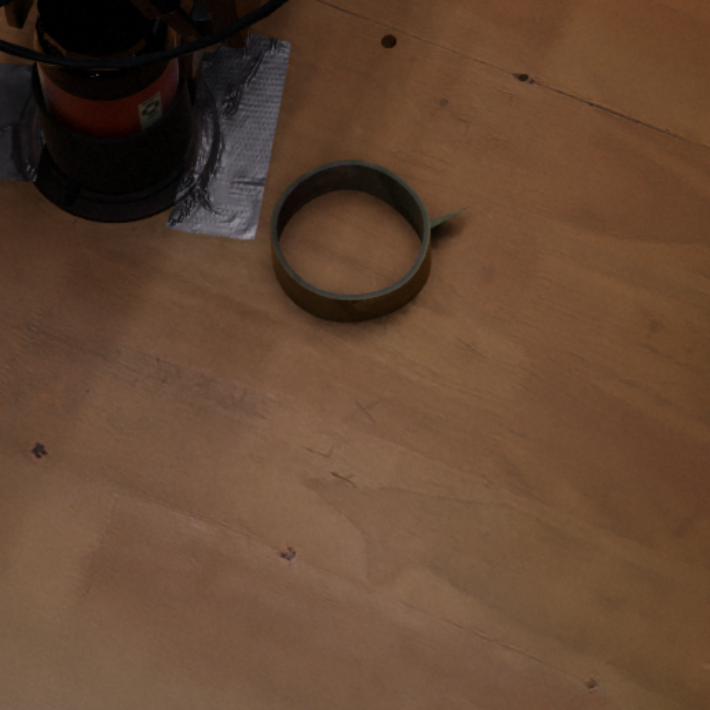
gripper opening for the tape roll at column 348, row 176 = 3.5 inches.
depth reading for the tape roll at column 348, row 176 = 40.6 inches.
